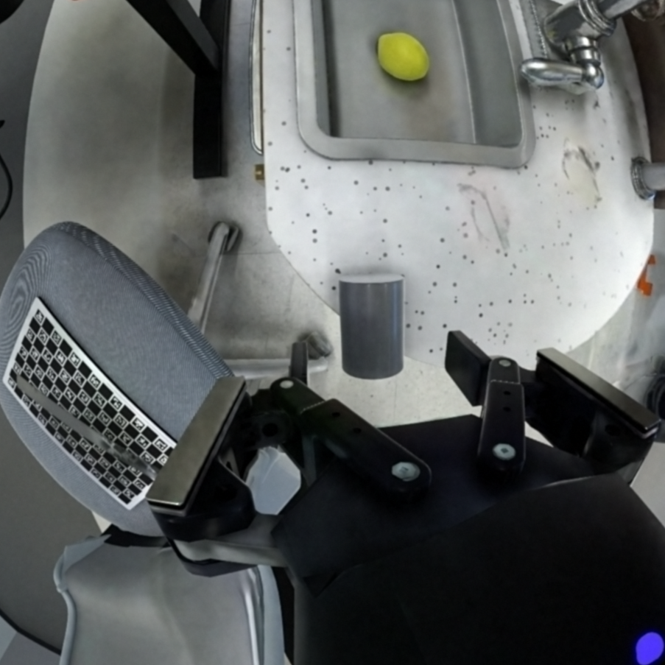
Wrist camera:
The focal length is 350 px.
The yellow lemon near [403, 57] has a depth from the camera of 8 inches.
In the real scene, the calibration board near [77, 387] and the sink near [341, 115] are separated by 18 inches, point to point.
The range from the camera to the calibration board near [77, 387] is 15 inches.
